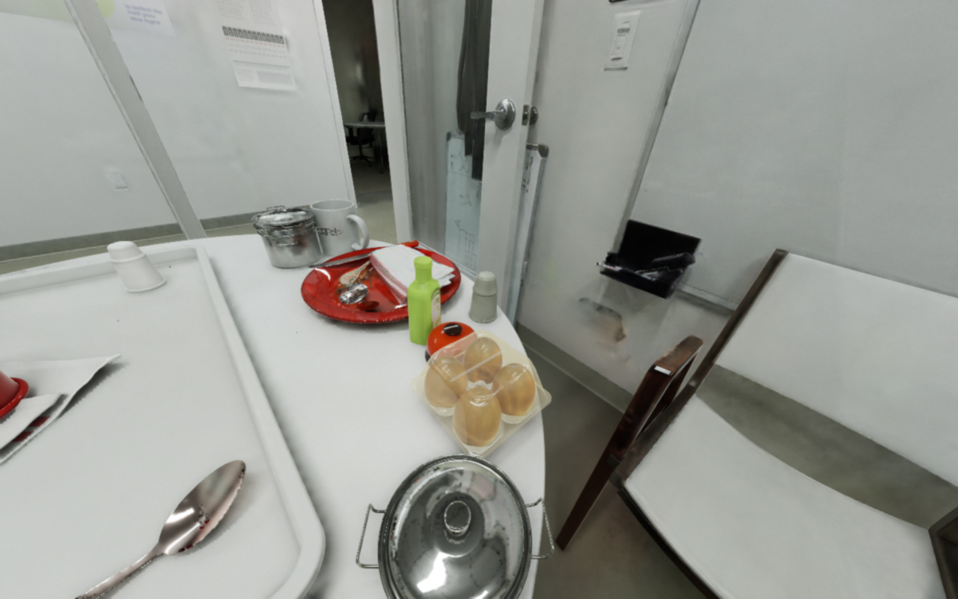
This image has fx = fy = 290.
**Question:** Quick check: width of the egg carton at (x=473, y=395) in cm?
**Answer:** 9.9cm

**Question:** Of the steel pot at (x=382, y=524) and the steel container at (x=283, y=257), which sits deeper in the scene?
**Answer:** the steel container

**Question:** which one is more distant the spoon at (x=200, y=502) or the chair at (x=888, y=386)
**Answer:** the chair

**Question:** distance camera the egg carton at (x=473, y=395)
(in cm)
**Answer:** 24.6cm

